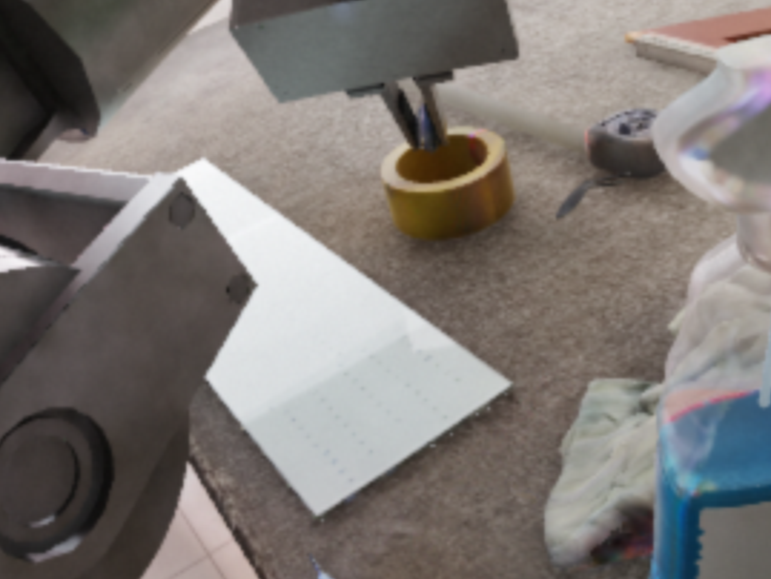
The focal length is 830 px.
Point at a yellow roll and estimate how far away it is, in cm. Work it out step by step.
Position in the image: (431, 202)
Opposite edges: (390, 203), (510, 166)
Apparent size = sqrt((510 - 390)^2 + (203 - 166)^2) = 126 px
Real size: about 9.8 cm
Distance from the camera = focal length * real size / apparent size = 830 * 9.8 / 126 = 64.6 cm
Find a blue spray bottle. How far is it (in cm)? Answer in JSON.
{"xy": [752, 557], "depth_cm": 28.1}
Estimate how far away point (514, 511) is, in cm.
42.1
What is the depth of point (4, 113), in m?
0.229
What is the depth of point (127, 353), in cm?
12.3
